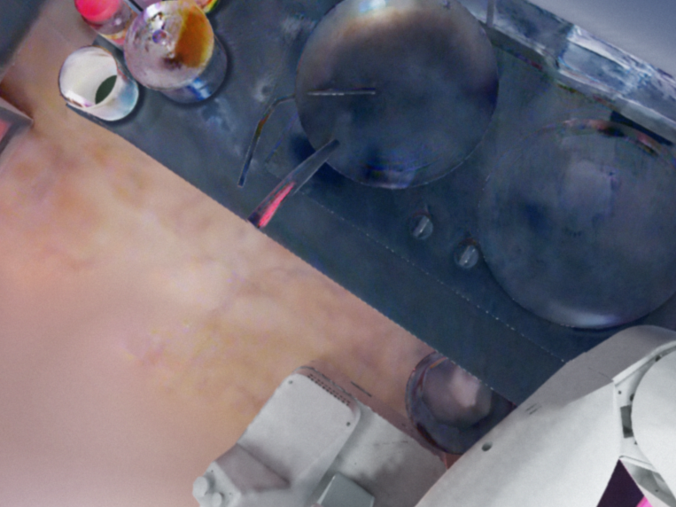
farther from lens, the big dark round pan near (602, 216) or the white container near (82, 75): the white container
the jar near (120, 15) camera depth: 103.4 centimetres
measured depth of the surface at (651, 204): 93.1 centimetres
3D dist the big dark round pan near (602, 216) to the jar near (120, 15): 91.9 centimetres
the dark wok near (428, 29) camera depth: 95.6 centimetres
